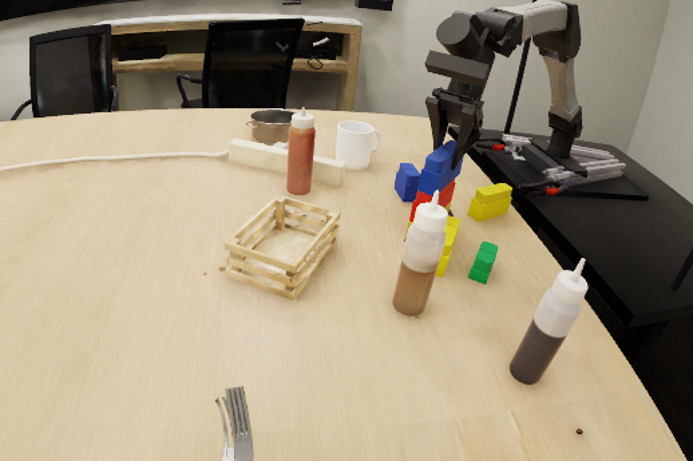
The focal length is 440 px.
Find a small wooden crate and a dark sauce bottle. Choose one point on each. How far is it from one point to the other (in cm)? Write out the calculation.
Small wooden crate: at (289, 273), depth ~ 58.0 cm
Dark sauce bottle: at (542, 340), depth ~ 45.5 cm
Offset across the image ~ 30.2 cm
Depth offset = 58.0 - 45.5 = 12.5 cm
Distance = sqrt(offset across the image**2 + depth offset**2) = sqrt(30.2**2 + 12.5**2) = 32.7 cm
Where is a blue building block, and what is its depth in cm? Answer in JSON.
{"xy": [432, 178], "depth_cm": 65.9}
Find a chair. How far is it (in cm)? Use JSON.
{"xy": [240, 52], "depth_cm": 179.7}
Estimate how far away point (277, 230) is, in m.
0.727
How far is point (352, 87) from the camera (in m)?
2.370
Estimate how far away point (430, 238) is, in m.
0.516
